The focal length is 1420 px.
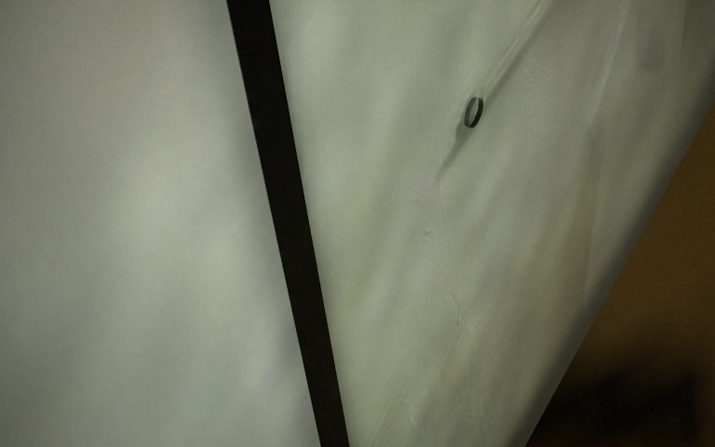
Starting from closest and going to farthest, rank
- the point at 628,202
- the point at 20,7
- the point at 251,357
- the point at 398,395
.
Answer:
the point at 20,7, the point at 251,357, the point at 398,395, the point at 628,202

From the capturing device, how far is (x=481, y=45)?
191.1cm

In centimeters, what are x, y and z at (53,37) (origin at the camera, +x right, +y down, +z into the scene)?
(-23.2, -14.2, 108.2)

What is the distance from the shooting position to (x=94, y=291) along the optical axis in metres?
1.251

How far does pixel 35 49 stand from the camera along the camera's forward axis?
1.068 meters

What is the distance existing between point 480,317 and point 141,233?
1.113 meters

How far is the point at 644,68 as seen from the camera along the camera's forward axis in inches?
108.27

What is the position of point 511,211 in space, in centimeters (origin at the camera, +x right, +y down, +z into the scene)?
(24.8, -1.9, 228.0)

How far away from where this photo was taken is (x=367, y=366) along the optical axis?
6.309 feet

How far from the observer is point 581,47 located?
232.6 centimetres

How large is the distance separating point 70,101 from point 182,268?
294 millimetres

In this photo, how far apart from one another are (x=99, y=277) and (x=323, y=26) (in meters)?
0.390

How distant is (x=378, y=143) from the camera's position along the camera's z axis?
5.602 ft

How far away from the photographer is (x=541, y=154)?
7.620ft

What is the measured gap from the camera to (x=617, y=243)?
3.040 m

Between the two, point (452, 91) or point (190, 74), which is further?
point (452, 91)

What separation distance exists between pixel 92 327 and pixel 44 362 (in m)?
0.066

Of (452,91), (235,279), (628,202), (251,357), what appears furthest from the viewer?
(628,202)

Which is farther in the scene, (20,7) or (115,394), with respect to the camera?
(115,394)

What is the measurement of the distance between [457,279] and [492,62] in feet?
1.169

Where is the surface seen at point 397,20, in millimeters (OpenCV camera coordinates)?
(46, -235, 1638)

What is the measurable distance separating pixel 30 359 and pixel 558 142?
1.363 metres
